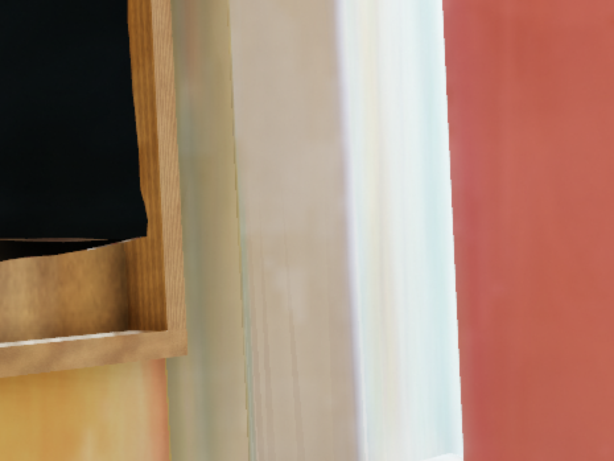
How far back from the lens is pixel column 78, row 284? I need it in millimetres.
401 mm.
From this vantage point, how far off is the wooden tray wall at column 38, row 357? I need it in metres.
0.367 m.
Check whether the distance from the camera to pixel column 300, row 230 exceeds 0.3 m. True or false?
True.
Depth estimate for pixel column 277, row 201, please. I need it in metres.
0.431 m.
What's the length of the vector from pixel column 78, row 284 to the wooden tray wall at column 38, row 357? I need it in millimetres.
39 mm.
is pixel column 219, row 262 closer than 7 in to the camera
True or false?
False.
